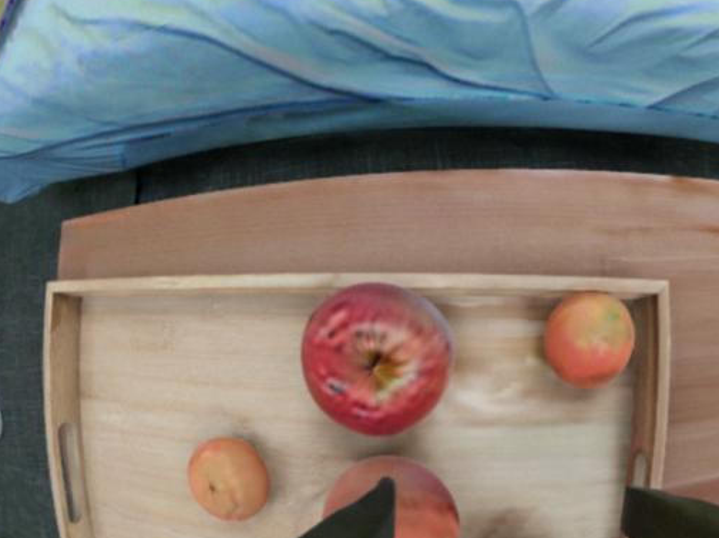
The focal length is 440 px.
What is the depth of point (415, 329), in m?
0.191
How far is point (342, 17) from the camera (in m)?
0.355
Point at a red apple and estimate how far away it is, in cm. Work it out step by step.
Pixel: (362, 340)
Opposite edges: (306, 323), (444, 392)
Apparent span = √((444 − 306)² + (392 − 323)²) = 154 px
Real span ≈ 7.2 cm
Depth = focal length × real span ÷ apparent span = 440 × 7.2 ÷ 154 = 20.6 cm
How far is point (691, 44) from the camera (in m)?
0.343
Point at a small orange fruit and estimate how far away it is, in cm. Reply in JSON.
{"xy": [222, 464], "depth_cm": 22.3}
